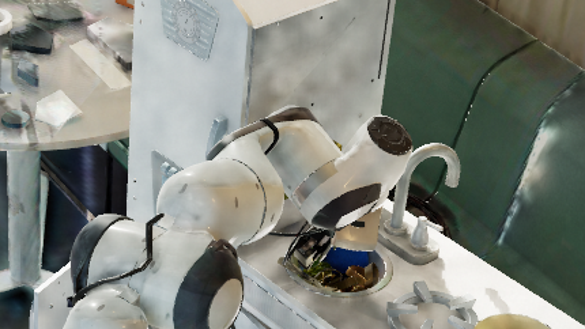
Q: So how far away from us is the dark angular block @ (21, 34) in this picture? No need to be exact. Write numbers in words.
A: Three hundred ninety-one centimetres
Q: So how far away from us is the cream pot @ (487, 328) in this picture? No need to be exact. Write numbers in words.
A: Two hundred twenty-eight centimetres
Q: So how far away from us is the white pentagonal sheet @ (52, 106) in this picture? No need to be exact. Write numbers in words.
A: Three hundred sixty-seven centimetres
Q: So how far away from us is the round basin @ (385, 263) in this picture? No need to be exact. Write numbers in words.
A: Two hundred fifty centimetres
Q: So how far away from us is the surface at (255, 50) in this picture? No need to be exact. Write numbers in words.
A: Two hundred thirty-two centimetres
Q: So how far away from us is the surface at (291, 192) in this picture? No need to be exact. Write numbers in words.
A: Two hundred twenty-four centimetres
